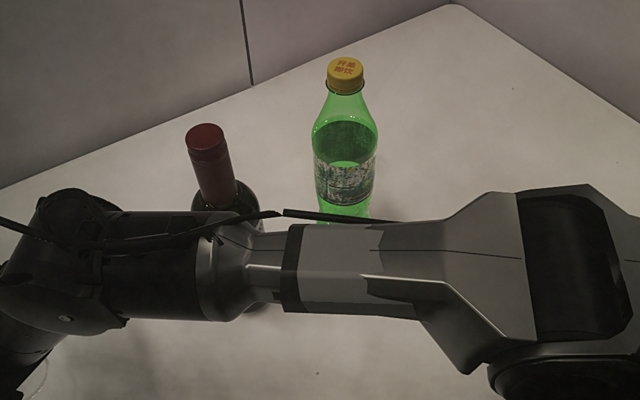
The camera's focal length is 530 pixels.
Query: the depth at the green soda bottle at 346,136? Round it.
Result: 46cm.
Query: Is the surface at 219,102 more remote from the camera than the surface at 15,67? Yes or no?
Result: Yes.
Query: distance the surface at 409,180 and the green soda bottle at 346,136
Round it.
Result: 23cm.
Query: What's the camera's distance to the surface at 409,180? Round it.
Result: 67cm.
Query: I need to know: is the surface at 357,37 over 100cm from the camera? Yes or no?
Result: No.
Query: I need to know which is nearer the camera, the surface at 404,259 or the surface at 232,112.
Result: The surface at 404,259.
